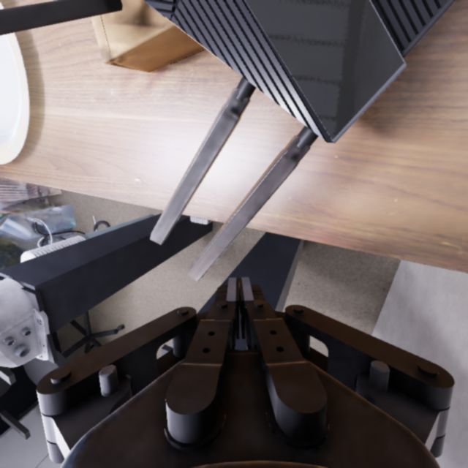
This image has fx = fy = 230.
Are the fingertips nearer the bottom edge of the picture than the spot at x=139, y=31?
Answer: Yes.
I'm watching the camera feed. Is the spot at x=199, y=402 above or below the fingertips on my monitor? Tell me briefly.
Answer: In the 2D image, the spot at x=199, y=402 is below the fingertips.
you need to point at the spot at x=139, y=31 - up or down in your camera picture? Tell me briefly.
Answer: Shift up.
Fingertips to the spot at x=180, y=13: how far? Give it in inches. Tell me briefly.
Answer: 7 inches in a straight line.
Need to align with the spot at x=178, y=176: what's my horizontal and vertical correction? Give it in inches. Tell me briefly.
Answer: Go 3 inches to the left and 3 inches up.
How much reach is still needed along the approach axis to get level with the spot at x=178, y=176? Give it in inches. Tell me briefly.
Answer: 6 inches from the fingertips.
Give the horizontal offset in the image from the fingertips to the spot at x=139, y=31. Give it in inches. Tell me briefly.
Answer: Close to 3 inches to the left.
